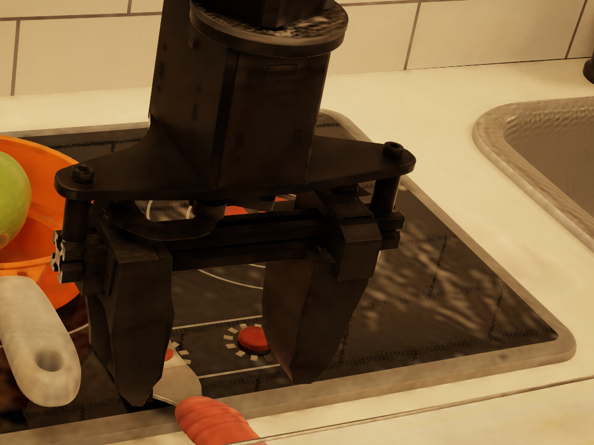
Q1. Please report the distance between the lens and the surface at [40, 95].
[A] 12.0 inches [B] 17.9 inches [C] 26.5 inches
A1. C

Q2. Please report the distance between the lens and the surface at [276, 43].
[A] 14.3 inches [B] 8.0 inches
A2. A

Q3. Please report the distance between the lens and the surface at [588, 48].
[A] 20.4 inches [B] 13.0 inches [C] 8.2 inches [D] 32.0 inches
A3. D

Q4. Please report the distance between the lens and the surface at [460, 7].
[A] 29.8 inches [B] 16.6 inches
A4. A

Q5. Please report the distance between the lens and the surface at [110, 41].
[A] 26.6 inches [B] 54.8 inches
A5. A

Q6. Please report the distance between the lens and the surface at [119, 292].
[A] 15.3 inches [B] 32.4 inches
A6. A

